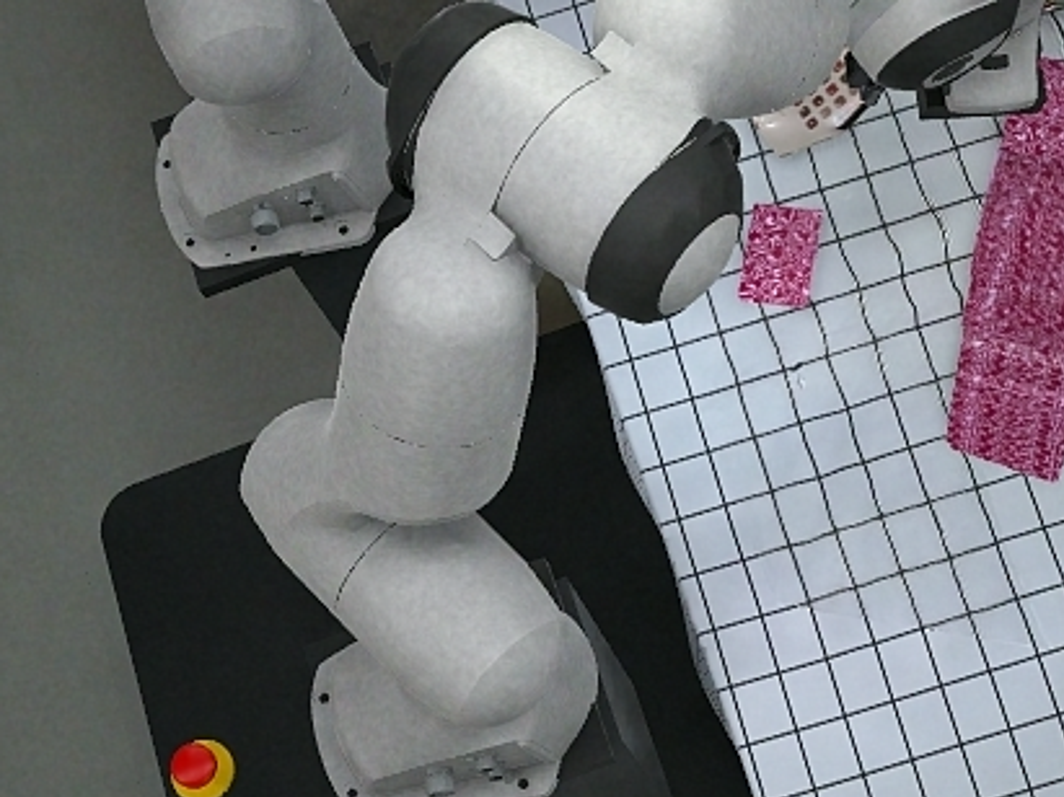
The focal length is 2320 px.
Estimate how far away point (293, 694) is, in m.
2.417
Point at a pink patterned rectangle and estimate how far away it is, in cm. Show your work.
Location: (790, 272)
Edges: (745, 249), (815, 261)
Size in the image = √((815 − 745)² + (261 − 249)²) = 71 px
True size ≈ 5.8 cm
Depth = focal length × true size / size in the image = 2320 × 5.8 / 71 = 189.5 cm
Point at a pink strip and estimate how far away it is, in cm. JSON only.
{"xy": [1044, 319], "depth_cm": 184.5}
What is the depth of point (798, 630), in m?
1.790
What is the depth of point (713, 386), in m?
1.869
